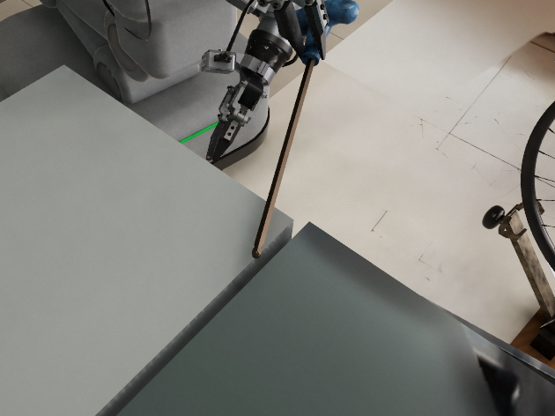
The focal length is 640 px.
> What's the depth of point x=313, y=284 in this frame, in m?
I'd estimate 0.5 m.
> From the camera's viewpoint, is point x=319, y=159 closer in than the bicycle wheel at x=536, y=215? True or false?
False.
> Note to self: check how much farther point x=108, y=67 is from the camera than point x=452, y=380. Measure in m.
The gap is 0.9 m.
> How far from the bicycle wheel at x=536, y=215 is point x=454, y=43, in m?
1.0 m
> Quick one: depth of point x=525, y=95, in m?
About 1.9 m.
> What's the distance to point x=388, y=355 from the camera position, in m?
Approximately 0.5 m.
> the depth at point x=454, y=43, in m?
Depth: 2.0 m.
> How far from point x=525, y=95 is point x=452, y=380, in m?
Approximately 1.6 m.
